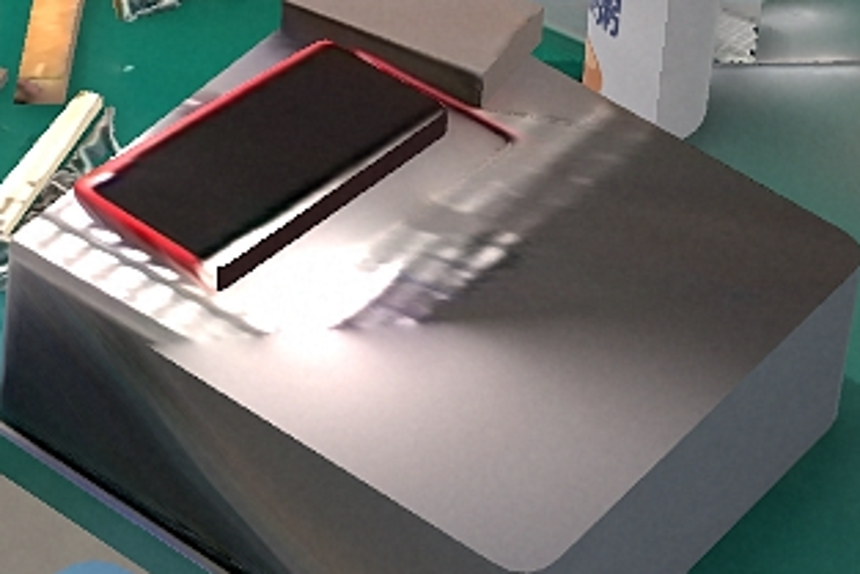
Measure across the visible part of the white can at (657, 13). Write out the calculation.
Physical span ≈ 6.4 cm
Opposite edges: (591, 6), (716, 21)
Span in the image = √((716 - 591)² + (21 - 6)²) = 126 px
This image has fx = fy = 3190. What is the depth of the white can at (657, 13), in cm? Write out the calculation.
Distance = focal length · physical span / span in the image = 3190 · 6.4 / 126 = 162.0 cm
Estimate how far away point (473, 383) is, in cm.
139.7
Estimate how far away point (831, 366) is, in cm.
147.9
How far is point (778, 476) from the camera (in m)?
1.486
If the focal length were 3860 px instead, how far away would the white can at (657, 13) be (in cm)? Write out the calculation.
Distance = focal length · physical span / span in the image = 3860 · 6.4 / 126 = 196.1 cm
